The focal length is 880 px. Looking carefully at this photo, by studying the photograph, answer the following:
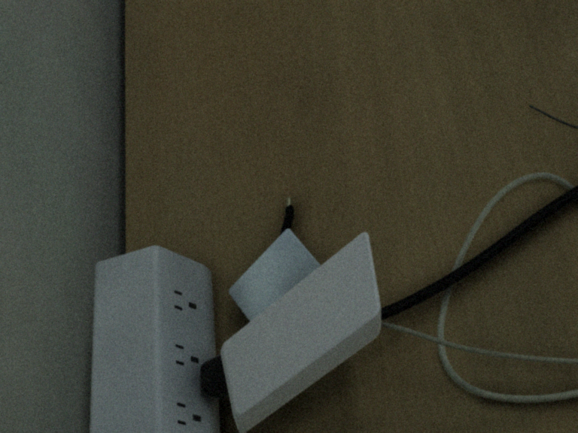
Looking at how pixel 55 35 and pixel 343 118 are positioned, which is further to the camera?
pixel 55 35

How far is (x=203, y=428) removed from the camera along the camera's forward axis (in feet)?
1.99

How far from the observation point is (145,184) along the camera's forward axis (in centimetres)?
77.7

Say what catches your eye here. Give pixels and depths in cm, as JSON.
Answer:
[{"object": "white cables", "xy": [564, 396], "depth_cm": 54.9}, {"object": "black cable", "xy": [500, 243], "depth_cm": 60.9}]

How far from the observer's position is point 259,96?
782 mm

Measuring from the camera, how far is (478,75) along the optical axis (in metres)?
0.71

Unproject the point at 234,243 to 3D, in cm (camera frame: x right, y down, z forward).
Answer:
(-4.4, 2.2, 70.9)

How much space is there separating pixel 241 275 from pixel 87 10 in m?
0.38

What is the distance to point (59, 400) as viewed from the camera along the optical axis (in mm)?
649

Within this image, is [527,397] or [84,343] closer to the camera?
[527,397]

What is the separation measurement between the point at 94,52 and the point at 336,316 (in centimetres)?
48.1

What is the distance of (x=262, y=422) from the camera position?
24.38 inches

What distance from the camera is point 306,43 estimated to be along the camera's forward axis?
2.607 feet

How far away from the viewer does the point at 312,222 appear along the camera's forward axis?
692 millimetres

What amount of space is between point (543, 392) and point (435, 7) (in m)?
0.36

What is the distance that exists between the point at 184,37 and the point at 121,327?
1.119 ft

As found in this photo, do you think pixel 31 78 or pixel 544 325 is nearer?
pixel 544 325

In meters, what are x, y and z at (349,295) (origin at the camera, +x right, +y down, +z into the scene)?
(0.037, 0.048, 0.544)
